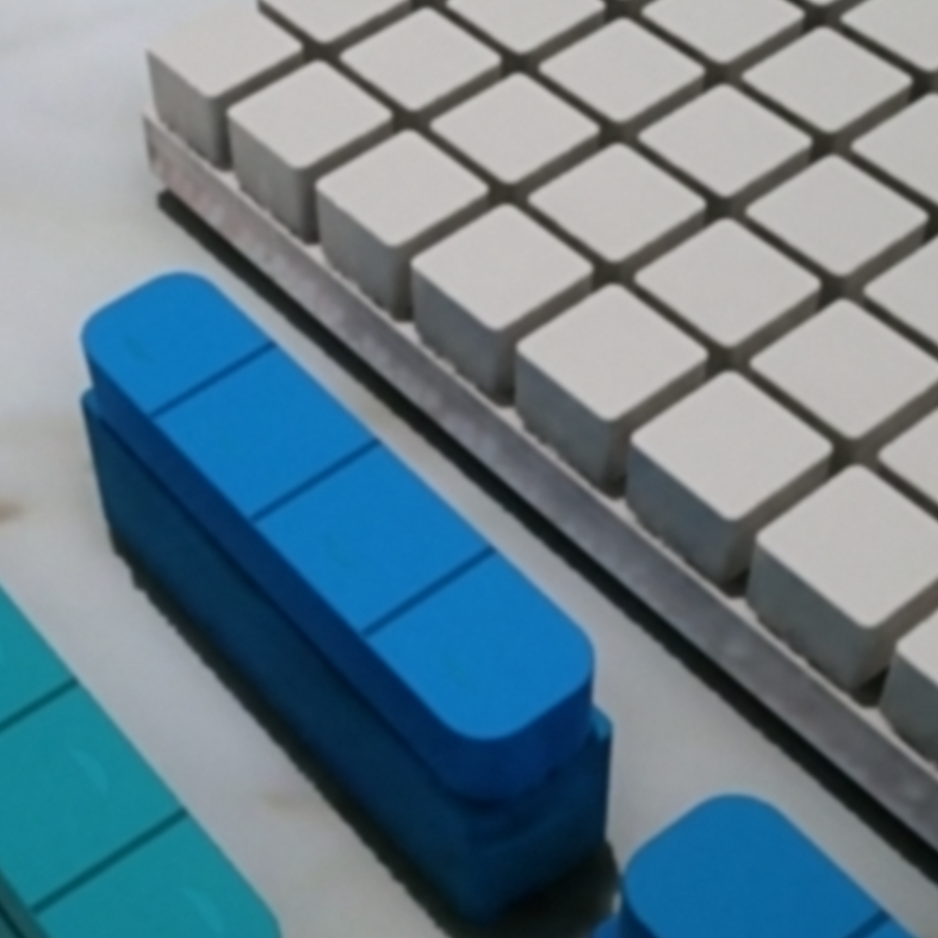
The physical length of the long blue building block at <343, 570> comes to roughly 5 in.
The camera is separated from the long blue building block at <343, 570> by 13 in.
